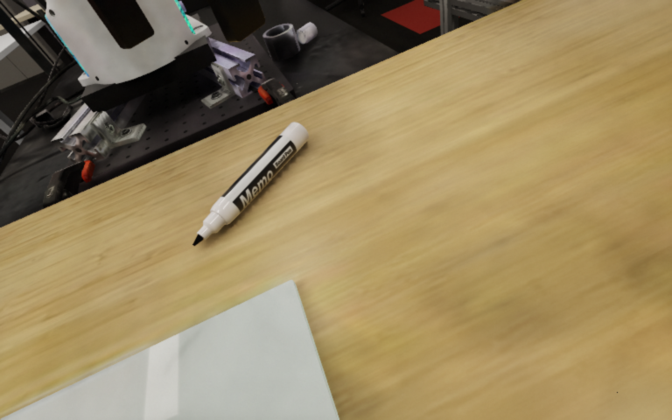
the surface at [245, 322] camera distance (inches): 6.4
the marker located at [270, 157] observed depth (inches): 9.1
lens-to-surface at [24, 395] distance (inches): 6.8
